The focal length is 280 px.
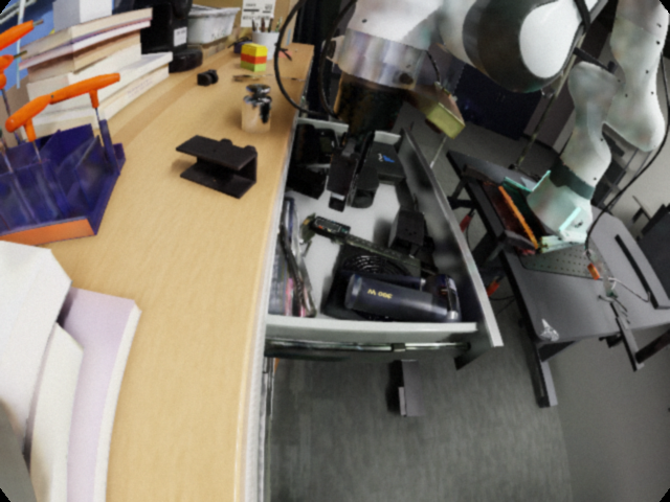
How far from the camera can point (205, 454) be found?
11.3 centimetres

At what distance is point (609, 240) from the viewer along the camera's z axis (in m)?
0.695

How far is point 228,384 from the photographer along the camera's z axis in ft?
0.471

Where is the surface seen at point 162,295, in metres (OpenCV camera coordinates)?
(-0.119, 0.031, 0.169)

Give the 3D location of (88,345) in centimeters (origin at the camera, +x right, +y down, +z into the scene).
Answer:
(-14.9, 5.7, 11.8)

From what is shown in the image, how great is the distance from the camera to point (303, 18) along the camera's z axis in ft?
3.285

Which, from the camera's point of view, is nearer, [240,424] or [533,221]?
[240,424]

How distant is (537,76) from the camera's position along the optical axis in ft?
0.511

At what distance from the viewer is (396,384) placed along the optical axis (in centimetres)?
108.0

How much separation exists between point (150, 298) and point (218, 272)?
5.4cm

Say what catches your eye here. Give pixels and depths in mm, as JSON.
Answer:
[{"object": "book", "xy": [67, 364], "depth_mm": 96}, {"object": "digital caliper", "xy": [334, 228], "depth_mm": 442}, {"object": "orange strip", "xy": [505, 196], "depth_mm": 566}, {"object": "black bracket", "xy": [226, 169], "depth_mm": 263}]

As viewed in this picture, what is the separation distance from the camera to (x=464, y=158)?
734mm

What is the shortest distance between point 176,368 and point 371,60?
0.293m

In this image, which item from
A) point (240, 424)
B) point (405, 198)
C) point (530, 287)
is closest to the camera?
point (240, 424)

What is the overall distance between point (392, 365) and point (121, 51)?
1.349m

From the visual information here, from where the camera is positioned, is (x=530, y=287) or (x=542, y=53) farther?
(x=530, y=287)

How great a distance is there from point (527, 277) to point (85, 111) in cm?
80.1

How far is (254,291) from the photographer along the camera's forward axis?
18.9 centimetres
